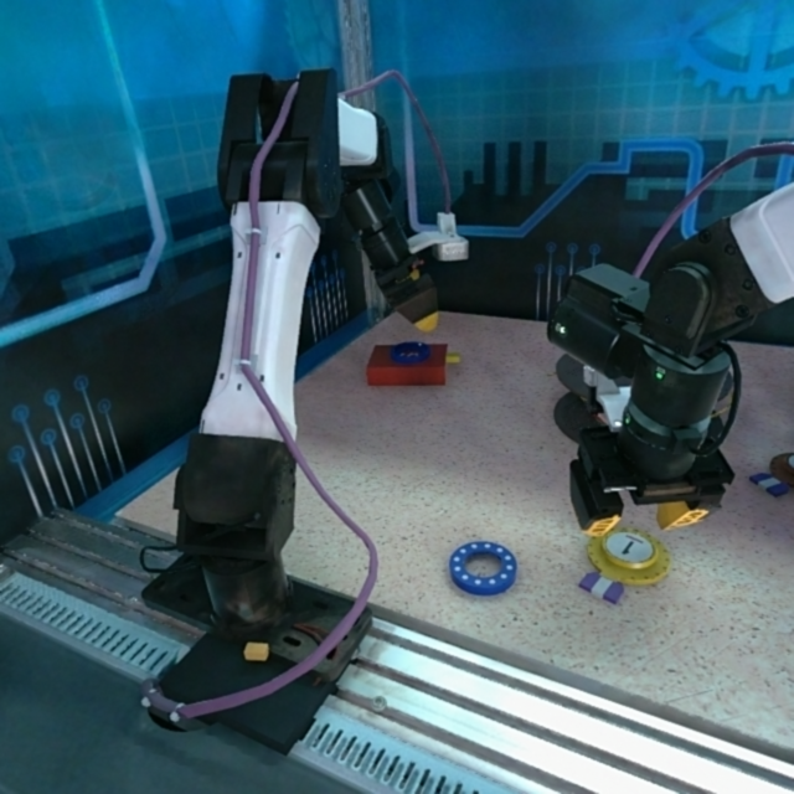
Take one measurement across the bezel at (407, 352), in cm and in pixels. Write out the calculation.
Physical size: about 6.1 cm
Endpoints: (389, 352), (430, 352)
Apparent size = 430 - 389 = 41 px
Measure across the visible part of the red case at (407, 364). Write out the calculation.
Physical size: about 11.9 cm
Endpoints: (367, 364), (447, 364)
Apparent size = 447 - 367 = 80 px
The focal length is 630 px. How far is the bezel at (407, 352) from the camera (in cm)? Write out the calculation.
Depth = focal length * physical size / apparent size = 630 * 6.1 / 41 = 93.7 cm
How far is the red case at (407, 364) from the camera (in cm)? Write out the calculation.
Depth = focal length * physical size / apparent size = 630 * 11.9 / 80 = 93.7 cm
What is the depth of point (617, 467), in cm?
48.7
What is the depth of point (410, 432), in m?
0.80
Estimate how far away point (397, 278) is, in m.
0.80
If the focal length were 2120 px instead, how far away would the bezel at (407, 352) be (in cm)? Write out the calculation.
Depth = focal length * physical size / apparent size = 2120 * 6.1 / 41 = 315.4 cm
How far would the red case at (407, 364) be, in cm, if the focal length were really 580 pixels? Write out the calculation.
Depth = focal length * physical size / apparent size = 580 * 11.9 / 80 = 86.3 cm
